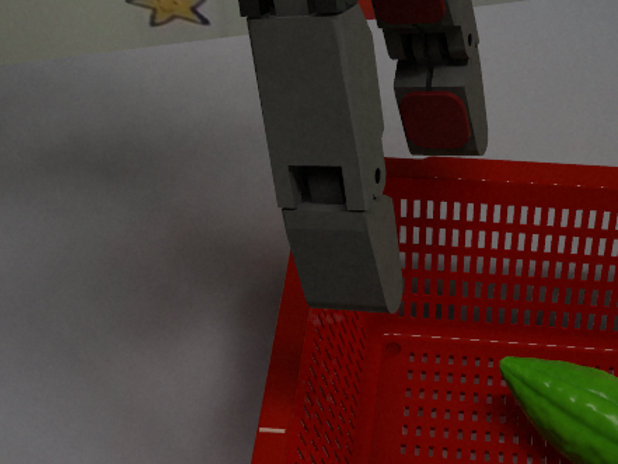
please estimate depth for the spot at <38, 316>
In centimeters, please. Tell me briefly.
70.7 cm.
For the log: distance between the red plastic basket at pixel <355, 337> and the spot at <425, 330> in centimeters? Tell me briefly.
About 5.2 cm, straight-line.
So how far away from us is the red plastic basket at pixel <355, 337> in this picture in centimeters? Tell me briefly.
Estimated at 64.2 cm.
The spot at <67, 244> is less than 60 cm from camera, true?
No
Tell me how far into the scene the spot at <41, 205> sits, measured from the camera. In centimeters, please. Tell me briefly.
About 76.5 cm.
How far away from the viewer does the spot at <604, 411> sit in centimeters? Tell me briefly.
Approximately 57.8 cm.
